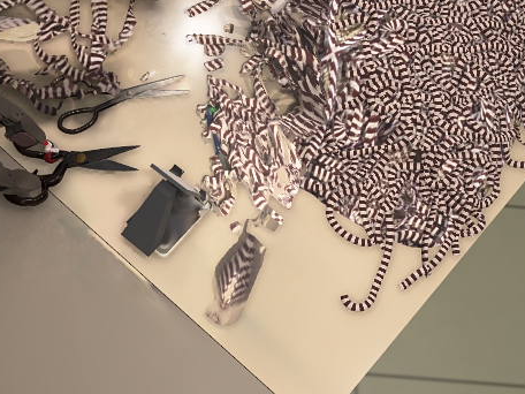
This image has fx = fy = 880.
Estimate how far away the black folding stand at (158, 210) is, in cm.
125.7
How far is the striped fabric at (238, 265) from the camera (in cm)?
133.8
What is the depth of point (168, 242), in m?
1.272
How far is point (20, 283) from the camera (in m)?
1.238
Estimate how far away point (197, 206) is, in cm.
130.1
